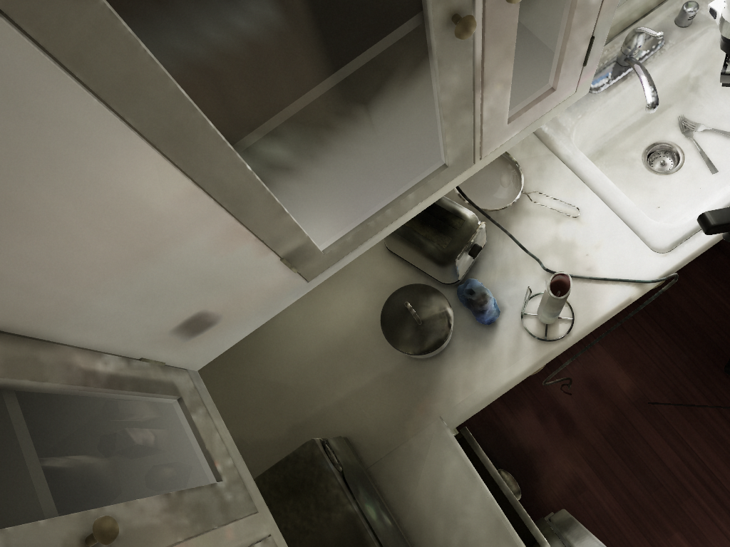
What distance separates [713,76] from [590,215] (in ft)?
2.128

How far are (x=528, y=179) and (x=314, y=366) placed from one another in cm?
76.8

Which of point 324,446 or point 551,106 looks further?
point 324,446

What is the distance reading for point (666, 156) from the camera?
154.9 centimetres

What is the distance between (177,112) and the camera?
1.452 feet

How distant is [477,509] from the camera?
1.176 meters

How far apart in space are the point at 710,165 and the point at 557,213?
21.03 inches

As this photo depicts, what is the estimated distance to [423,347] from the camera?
1.192m

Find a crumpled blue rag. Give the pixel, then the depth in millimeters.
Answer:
(484, 298), 1243 millimeters

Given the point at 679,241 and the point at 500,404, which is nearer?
the point at 679,241

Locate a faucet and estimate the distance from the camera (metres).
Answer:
(635, 41), 1.301 metres

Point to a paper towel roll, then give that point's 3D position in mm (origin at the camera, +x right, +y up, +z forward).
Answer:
(548, 310), at (403, -80, 1115)

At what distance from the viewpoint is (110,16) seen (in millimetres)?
348

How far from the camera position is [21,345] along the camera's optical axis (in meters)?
0.551

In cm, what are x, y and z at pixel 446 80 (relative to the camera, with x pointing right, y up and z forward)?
(10.2, 24.1, 63.3)

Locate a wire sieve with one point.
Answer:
[495, 196]

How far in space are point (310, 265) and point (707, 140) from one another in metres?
1.342

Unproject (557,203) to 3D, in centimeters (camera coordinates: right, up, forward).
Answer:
(51.0, 18.6, 134.5)

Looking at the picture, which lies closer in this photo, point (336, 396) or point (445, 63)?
point (445, 63)

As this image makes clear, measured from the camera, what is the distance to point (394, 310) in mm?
1222

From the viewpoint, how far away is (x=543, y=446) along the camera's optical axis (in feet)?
6.585

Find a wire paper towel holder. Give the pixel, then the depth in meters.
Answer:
[545, 335], 1.251 meters
